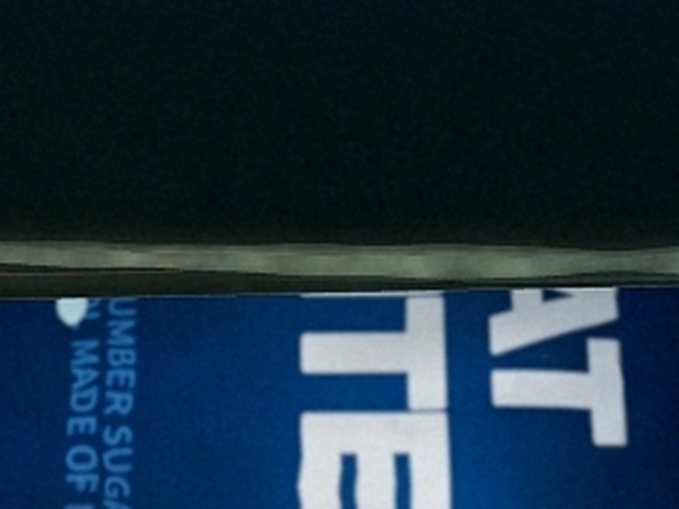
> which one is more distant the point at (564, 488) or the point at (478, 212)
the point at (564, 488)
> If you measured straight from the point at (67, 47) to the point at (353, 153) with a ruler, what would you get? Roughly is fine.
about 1 inch
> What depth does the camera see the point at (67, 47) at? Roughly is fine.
about 5 inches
